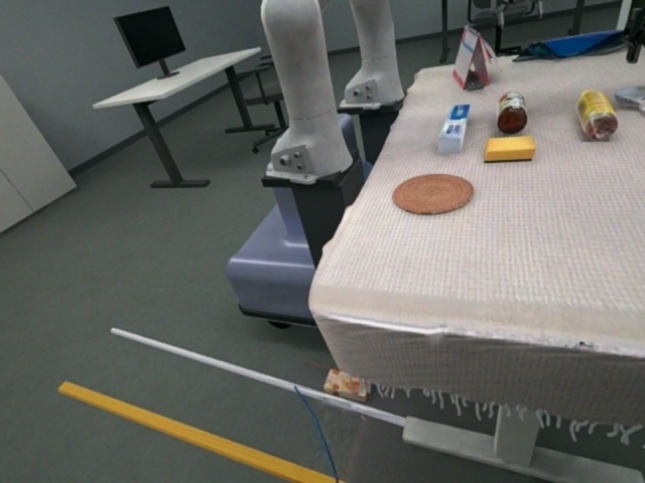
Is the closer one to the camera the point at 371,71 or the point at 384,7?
the point at 384,7

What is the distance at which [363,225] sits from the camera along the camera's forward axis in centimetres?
68.9

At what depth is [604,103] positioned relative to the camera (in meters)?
0.765

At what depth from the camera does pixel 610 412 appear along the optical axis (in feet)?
1.534

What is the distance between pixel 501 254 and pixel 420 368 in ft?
0.698

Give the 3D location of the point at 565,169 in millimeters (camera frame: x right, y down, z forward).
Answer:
(469, -139, 697)

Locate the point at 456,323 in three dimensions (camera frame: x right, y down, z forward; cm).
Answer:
(17.3, 10.6, 46.7)

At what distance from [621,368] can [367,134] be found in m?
1.035

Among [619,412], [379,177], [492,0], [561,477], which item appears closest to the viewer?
[619,412]

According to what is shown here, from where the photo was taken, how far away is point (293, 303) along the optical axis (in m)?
1.259

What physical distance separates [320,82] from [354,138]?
0.456 metres

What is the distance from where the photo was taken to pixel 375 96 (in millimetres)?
1191

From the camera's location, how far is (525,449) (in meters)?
0.873

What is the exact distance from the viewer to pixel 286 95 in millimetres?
779

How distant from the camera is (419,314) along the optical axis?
1.612ft

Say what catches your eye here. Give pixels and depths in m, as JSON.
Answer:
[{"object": "desk calendar", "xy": [473, 42], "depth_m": 1.149}, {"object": "yellow sponge", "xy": [496, 147], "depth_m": 0.768}, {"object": "brown woven round coaster", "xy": [420, 199], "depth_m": 0.709}, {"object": "dark brown bottle", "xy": [512, 108], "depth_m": 0.829}]

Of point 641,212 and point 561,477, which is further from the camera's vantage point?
point 561,477

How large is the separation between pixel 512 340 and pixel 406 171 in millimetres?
481
